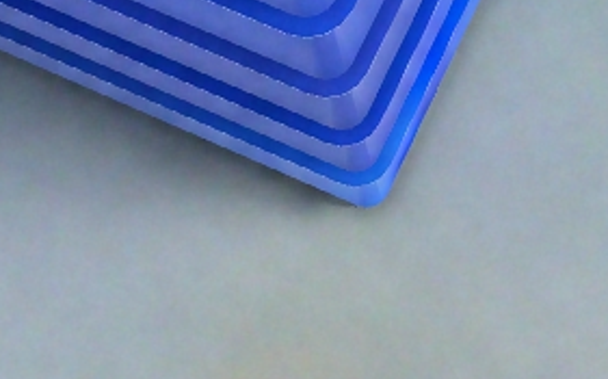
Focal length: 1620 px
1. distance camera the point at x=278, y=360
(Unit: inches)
I'd estimate 29.5 in.
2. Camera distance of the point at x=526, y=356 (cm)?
73.7 cm from the camera.
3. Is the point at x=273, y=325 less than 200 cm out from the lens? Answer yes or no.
yes
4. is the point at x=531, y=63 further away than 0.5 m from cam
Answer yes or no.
yes
